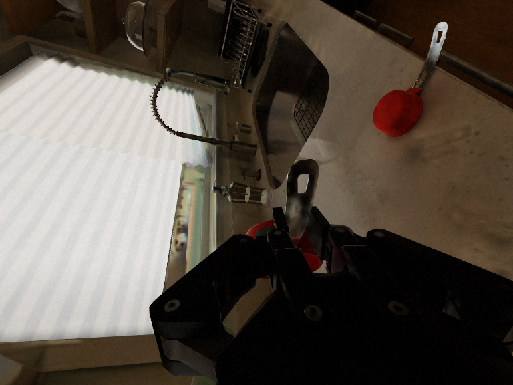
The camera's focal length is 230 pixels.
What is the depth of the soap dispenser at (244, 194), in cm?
78.3
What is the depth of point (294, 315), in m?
0.068
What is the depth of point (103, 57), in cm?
133.8
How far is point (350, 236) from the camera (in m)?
0.117
